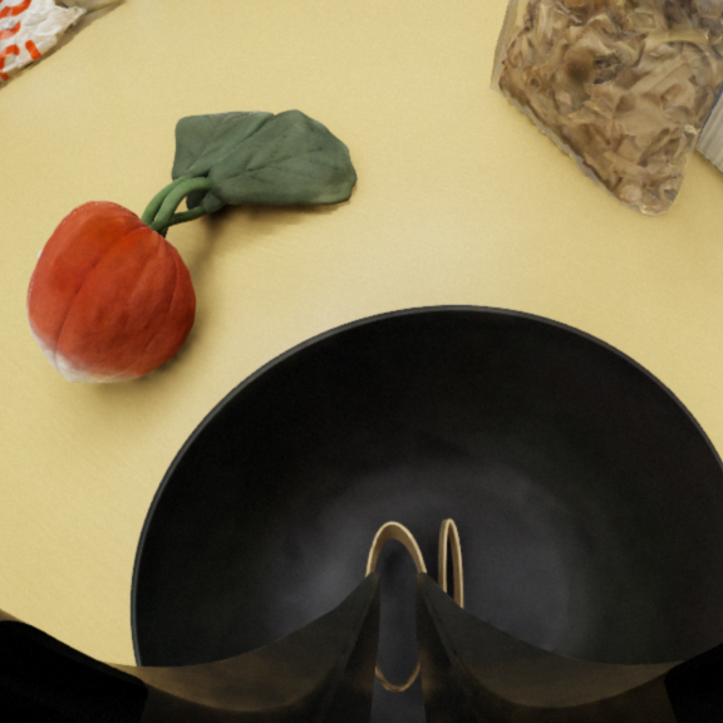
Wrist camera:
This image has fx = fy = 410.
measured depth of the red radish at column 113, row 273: 124 mm
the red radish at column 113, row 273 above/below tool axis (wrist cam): up by 81 mm
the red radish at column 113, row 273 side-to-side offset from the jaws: left by 103 mm
